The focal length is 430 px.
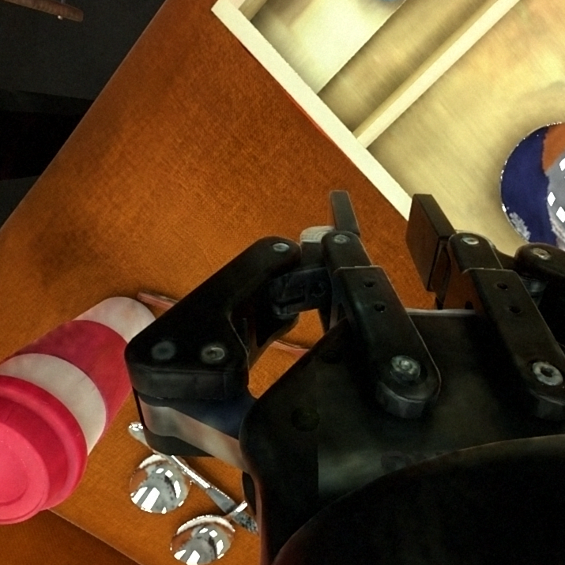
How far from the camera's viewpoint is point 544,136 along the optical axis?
20.5 cm

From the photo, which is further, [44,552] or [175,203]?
[44,552]

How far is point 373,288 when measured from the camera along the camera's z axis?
0.097 metres

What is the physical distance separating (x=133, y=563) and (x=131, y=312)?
1.227 feet

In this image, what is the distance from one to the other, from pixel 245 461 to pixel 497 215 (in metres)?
0.217

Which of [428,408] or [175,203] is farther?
[175,203]

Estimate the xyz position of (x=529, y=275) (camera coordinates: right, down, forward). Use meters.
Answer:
(0.070, -0.002, 0.118)

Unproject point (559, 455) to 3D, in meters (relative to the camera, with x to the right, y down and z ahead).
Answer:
(0.027, 0.017, 0.041)

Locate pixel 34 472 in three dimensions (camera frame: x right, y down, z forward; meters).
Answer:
(-0.140, 0.107, 0.253)

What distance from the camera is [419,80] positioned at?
0.595 ft

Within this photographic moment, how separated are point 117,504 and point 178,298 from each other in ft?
0.898

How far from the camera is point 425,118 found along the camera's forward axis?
21.8cm

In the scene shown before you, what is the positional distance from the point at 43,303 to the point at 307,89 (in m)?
0.364

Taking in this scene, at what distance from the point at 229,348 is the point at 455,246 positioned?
0.074 metres

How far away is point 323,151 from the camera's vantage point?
0.343 metres

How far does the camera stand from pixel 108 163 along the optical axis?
386 mm

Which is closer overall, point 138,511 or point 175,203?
point 175,203

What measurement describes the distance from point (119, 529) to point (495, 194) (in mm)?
542

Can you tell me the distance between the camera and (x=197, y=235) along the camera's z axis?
0.382 m

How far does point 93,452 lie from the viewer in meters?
0.480

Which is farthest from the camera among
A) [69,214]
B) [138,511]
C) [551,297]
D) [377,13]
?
[138,511]

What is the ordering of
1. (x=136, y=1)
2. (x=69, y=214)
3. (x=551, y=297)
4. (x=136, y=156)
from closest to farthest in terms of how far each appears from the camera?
(x=551, y=297) < (x=136, y=156) < (x=69, y=214) < (x=136, y=1)

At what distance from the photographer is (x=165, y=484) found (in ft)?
1.591
